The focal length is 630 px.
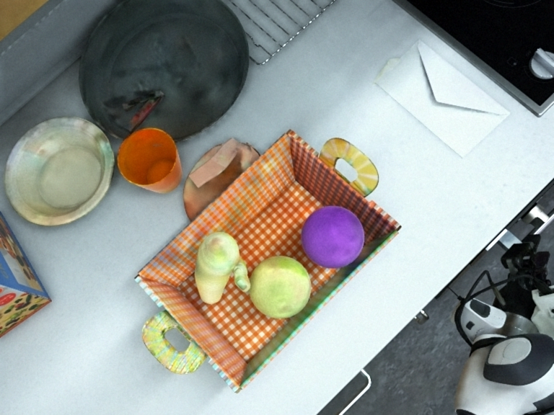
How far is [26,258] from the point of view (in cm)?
86.7

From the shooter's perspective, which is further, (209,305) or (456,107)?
(456,107)

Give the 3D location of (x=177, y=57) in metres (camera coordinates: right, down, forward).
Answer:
(-0.147, -0.221, 0.929)

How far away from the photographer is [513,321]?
3.093 ft

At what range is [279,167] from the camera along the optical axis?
2.644 ft

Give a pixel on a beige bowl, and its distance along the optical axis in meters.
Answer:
(41,167), 0.906 meters

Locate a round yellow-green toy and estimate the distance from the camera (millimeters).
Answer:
(287, 287), 713 millimeters

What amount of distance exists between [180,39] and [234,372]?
19.57 inches

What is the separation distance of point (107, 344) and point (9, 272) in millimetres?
154

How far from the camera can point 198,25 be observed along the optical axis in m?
0.94

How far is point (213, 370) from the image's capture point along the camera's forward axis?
80.3 cm

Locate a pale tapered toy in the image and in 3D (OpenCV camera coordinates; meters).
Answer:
(212, 261), at (-0.071, 0.060, 0.691)

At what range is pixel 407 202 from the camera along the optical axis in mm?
835

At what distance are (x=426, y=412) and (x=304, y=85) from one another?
3.362ft

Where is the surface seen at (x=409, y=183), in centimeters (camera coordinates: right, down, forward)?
(17.7, -3.2, 84.1)

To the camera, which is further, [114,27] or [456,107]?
[114,27]

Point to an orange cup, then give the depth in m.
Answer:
(133, 166), 0.851 m

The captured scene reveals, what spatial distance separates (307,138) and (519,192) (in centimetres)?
29.0

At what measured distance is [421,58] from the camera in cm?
88.7

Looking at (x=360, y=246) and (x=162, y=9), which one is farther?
(x=162, y=9)

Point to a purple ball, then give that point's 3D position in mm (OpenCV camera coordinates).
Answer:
[325, 241], at (55, 38, 713)

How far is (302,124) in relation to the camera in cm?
88.2

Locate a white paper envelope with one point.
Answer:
(434, 106)
